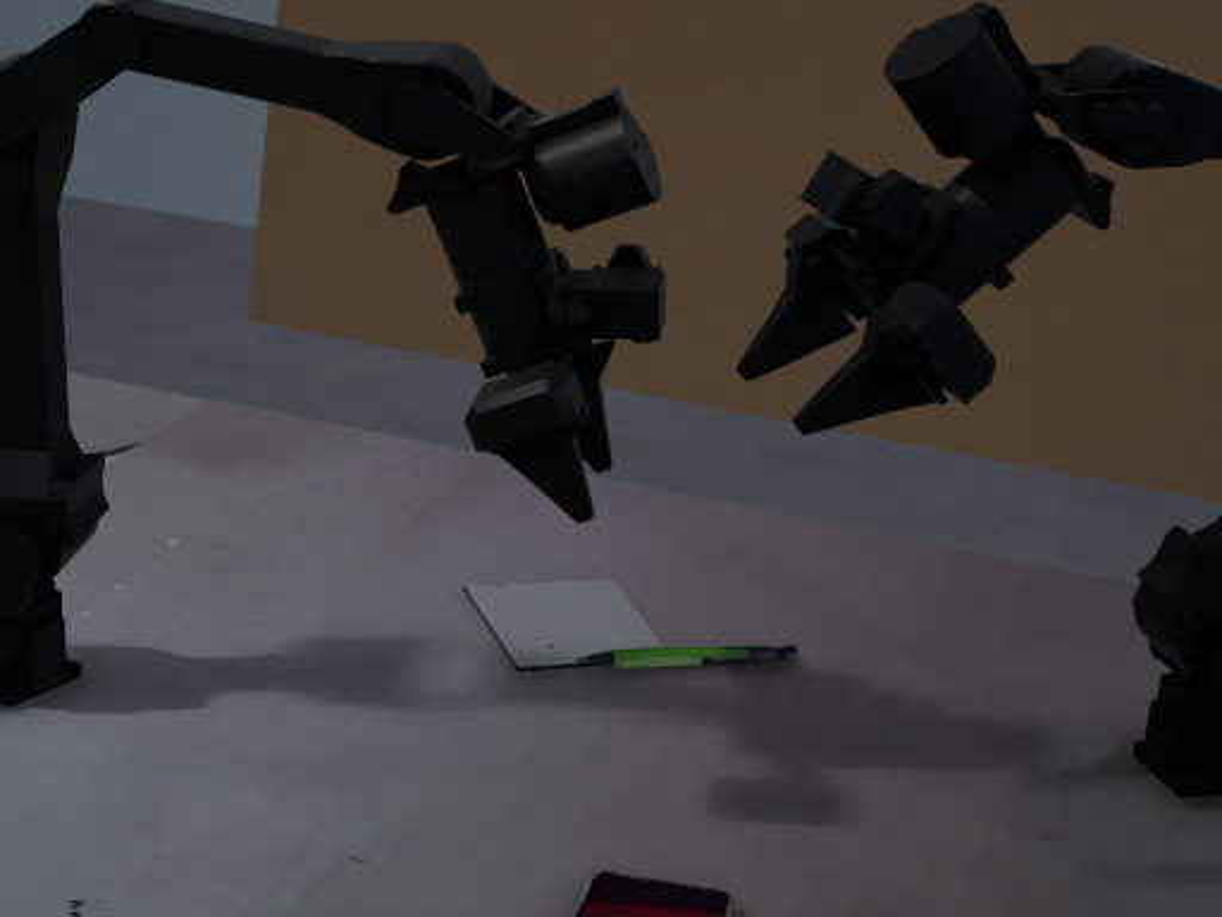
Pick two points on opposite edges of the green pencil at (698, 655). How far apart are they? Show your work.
True size ≈ 15.4 cm
Edge pixels: (575, 659), (797, 653)
Size in the image = √((797 - 575)² + (659 - 653)²) = 222 px
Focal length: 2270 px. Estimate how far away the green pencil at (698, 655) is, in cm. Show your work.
Depth = focal length × true size / size in the image = 2270 × 15.4 / 222 = 157.5 cm
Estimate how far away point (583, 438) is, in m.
1.396
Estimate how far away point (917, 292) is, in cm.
118.0
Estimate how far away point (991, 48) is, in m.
1.203
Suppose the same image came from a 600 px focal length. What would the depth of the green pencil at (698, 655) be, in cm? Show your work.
Depth = focal length × true size / size in the image = 600 × 15.4 / 222 = 41.6 cm
